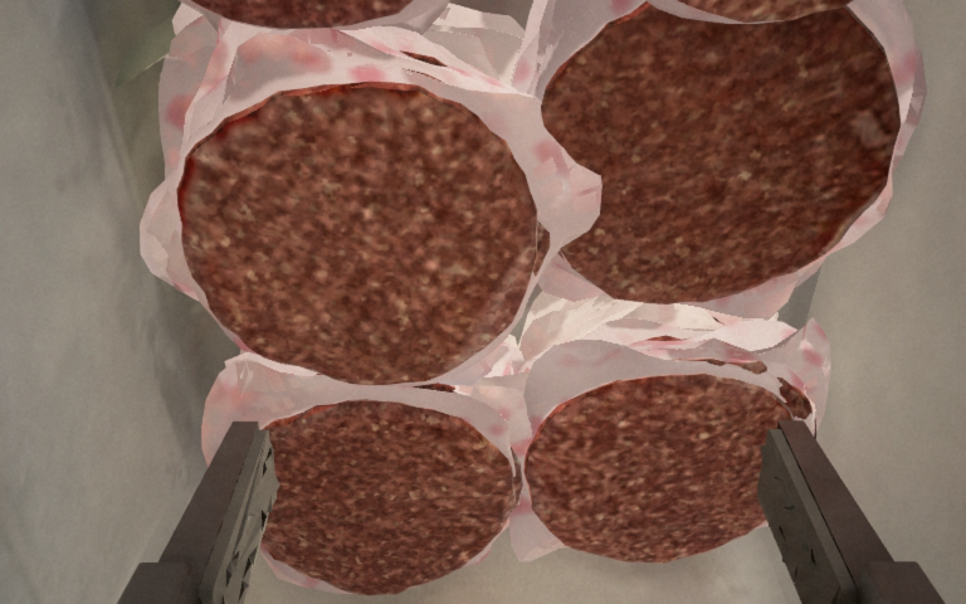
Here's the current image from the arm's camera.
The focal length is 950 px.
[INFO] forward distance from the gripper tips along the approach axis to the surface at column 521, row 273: 15.9 cm
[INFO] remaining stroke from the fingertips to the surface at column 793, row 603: 18.7 cm
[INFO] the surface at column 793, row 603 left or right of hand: Right
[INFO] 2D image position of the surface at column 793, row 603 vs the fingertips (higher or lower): Lower
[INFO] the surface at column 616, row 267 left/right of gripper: Right
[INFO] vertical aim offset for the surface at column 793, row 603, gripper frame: Down by 22.2 cm
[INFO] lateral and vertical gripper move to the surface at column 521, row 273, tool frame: Right by 0.7 cm, down by 4.1 cm
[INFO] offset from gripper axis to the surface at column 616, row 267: Right by 4.2 cm, down by 4.5 cm
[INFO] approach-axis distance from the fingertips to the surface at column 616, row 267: 17.3 cm
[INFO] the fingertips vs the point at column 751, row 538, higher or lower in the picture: Higher
